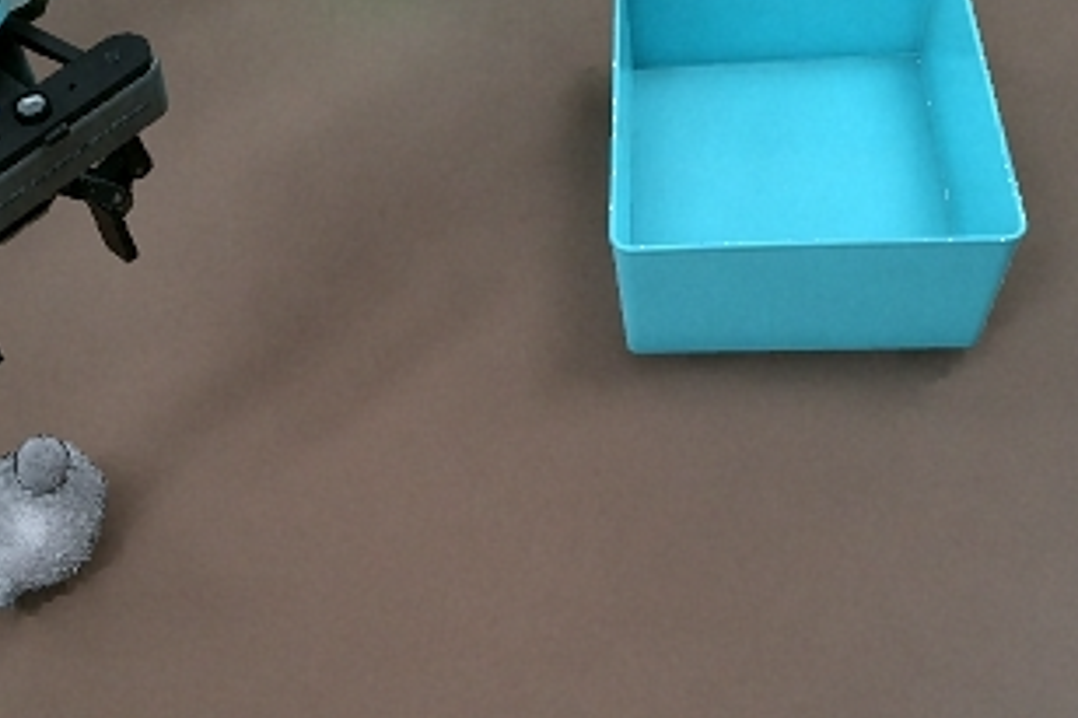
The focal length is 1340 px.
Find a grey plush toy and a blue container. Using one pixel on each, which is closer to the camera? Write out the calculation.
Grey plush toy: at (26, 516), depth ~ 78.7 cm
Blue container: at (796, 197), depth ~ 95.8 cm
Comparison: 78.7 < 95.8
Answer: grey plush toy
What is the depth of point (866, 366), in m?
0.863
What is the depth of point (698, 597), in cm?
77.4
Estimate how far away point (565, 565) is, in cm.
79.8
